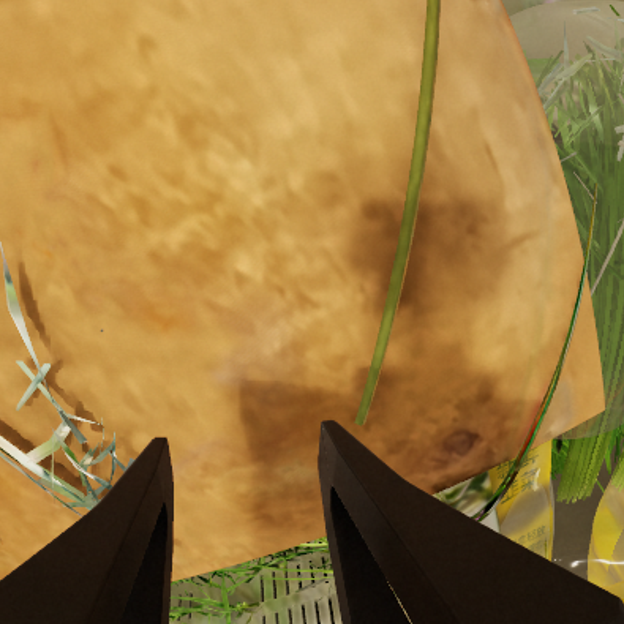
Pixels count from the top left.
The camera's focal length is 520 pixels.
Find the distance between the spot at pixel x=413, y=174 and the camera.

14.8 cm.

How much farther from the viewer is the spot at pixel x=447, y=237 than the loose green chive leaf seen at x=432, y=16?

2.8 cm.

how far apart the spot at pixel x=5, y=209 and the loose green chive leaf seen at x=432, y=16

14.0 cm.

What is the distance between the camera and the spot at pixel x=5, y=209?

13.7 cm.

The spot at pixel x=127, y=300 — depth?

15.3 cm.

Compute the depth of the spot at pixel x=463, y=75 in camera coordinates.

14.1 cm.

